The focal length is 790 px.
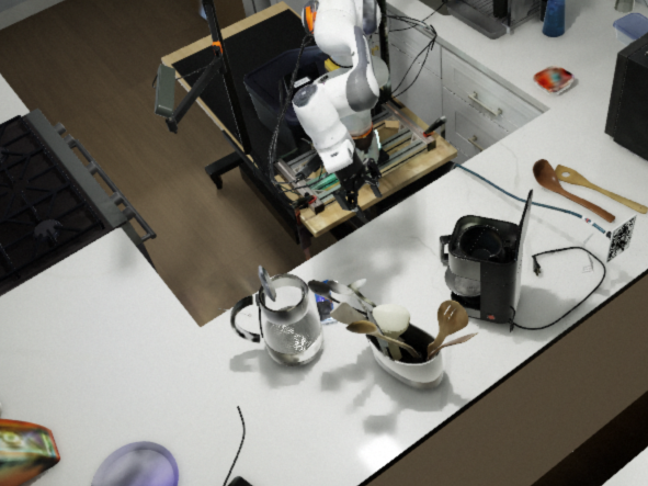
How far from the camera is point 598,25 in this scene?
2.812 m

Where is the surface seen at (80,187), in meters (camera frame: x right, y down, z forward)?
(-0.810, -0.186, 2.623)

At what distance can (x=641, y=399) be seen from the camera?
2.849 meters

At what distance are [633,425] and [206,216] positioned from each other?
2.057 meters

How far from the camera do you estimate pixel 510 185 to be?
2.372 meters

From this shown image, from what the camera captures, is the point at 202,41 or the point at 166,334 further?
the point at 202,41

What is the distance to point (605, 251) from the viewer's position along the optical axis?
2.168 metres

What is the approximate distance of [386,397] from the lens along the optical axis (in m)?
1.971

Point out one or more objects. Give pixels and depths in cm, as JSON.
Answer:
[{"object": "filter basket", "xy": [467, 237], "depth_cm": 199.0}, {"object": "glass electric kettle", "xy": [285, 300], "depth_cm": 208.3}, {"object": "black power cord", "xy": [535, 269], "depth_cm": 214.3}, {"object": "blue tapered cylinder", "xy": [555, 2], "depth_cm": 270.9}]

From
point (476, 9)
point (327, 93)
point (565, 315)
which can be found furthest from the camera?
point (476, 9)

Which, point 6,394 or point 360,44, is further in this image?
point 6,394

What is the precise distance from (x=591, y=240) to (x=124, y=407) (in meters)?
1.349

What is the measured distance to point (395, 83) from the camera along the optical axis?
11.183ft

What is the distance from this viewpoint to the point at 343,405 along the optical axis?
1.974 metres

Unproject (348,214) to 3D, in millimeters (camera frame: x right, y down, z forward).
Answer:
(81, -96, 2648)

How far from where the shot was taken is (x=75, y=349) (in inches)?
86.55

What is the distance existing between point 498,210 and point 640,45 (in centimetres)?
60.3

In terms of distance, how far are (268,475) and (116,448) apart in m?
0.402
